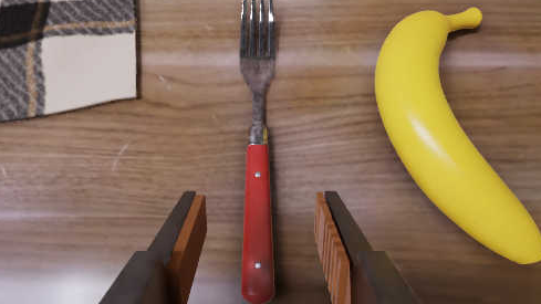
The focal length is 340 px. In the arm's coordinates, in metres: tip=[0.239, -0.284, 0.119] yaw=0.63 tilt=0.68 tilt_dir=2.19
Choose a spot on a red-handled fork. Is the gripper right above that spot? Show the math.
Red-handled fork: at (256, 203)
Spot straight below the gripper: (259, 234)
Error right in the picture: about -0.002 m
Error up in the picture: about 0.018 m
Picture right, in the arm's axes = (cos(yaw), sin(yaw)) = (cos(0.63), sin(0.63)) = (0.808, 0.589)
Picture up, in the arm's axes = (-sin(yaw), cos(yaw)) = (-0.589, 0.808)
Move = error right * picture right + error up * picture up = -0.002 * (0.808, 0.589) + 0.018 * (-0.589, 0.808) = (-0.012, 0.013) m
New position = tip + move = (0.239, -0.284) + (-0.012, 0.013) = (0.227, -0.271) m
Distance to move = sqrt((-0.012)^2 + 0.013^2) = 0.018 m
Lined up (within 0.02 m)? 0.018 < 0.02, so yes
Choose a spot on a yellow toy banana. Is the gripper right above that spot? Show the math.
Yellow toy banana: at (463, 167)
Spot straight below the gripper: (259, 234)
Error right in the picture: about 0.105 m
Error up in the picture: about 0.032 m
Picture right, in the arm's axes = (cos(yaw), sin(yaw)) = (cos(0.63), sin(0.63)) = (0.808, 0.589)
Picture up, in the arm's axes = (-sin(yaw), cos(yaw)) = (-0.589, 0.808)
Move = error right * picture right + error up * picture up = 0.105 * (0.808, 0.589) + 0.032 * (-0.589, 0.808) = (0.066, 0.088) m
New position = tip + move = (0.239, -0.284) + (0.066, 0.088) = (0.305, -0.196) m
Distance to move = sqrt(0.066^2 + 0.088^2) = 0.110 m
Lined up (within 0.02 m)? 0.110 >= 0.02, so no
